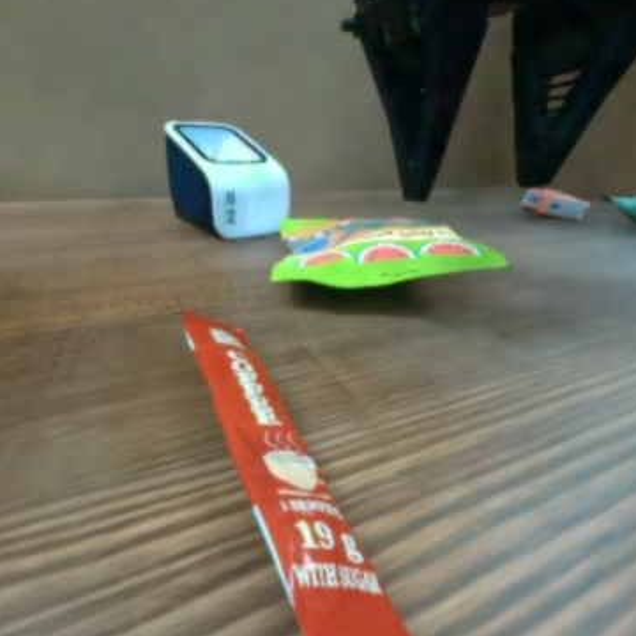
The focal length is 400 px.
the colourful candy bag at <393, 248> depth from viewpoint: 11.0 in
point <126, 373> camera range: 6.4 in
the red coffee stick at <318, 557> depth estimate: 3.2 in
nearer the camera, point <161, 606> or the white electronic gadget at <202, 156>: point <161, 606>
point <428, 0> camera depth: 6.7 in
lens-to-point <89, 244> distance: 13.0 in
